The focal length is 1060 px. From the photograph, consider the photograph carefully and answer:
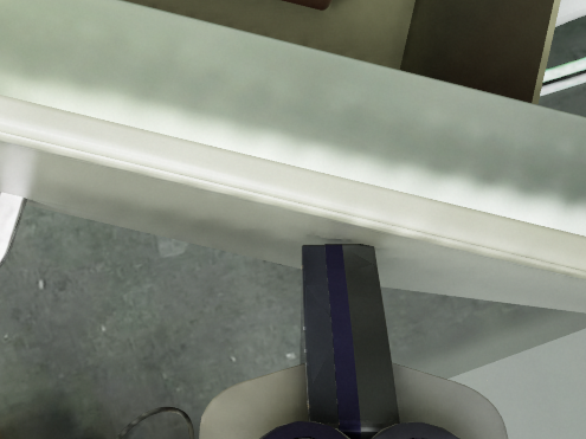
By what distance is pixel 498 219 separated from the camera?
116 millimetres

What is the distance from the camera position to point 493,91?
0.272 metres

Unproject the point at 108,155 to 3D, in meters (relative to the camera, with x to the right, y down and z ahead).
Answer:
(-0.019, -0.007, 0.111)

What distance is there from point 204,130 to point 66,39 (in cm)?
1.7

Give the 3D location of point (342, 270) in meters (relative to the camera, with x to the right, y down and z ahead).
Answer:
(0.007, 0.007, 0.143)

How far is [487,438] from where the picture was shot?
12.2cm

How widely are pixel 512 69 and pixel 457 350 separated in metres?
1.230

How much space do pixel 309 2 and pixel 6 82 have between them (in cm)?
29.8

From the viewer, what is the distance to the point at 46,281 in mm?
1395

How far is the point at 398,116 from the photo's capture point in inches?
4.53

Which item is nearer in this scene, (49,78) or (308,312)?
(49,78)

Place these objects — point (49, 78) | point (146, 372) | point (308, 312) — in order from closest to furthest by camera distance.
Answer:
point (49, 78), point (308, 312), point (146, 372)

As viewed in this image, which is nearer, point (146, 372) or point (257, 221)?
point (257, 221)

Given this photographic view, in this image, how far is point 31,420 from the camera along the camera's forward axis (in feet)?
4.548

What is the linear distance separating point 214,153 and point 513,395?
1411 millimetres

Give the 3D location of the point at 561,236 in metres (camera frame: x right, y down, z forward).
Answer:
(0.029, 0.002, 0.117)

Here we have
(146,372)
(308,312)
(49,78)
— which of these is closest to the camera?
(49,78)

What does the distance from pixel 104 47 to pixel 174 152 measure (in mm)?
13

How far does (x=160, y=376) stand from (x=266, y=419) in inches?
51.56

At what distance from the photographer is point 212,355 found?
4.653 ft

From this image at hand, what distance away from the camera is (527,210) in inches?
4.58

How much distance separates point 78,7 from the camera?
0.111 metres

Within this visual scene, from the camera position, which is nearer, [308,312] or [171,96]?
[171,96]
